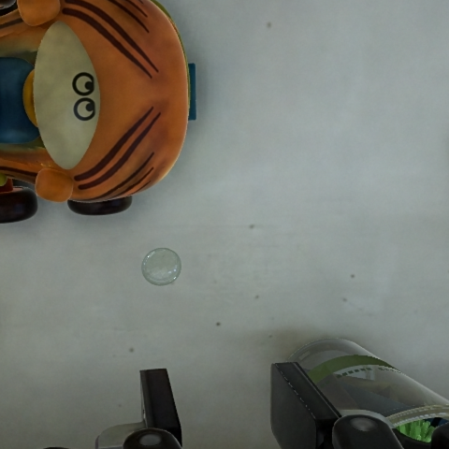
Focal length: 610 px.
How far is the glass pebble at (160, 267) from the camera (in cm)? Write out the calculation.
Real size: about 1.9 cm
Edge pixels: (141, 267), (181, 267)
Size in pixels = 181 - 141 = 40 px
Depth = focal length * real size / size in pixels = 610 * 1.9 / 40 = 29.0 cm
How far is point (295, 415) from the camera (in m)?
0.150
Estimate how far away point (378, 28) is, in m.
0.267
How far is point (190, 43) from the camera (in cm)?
26.6
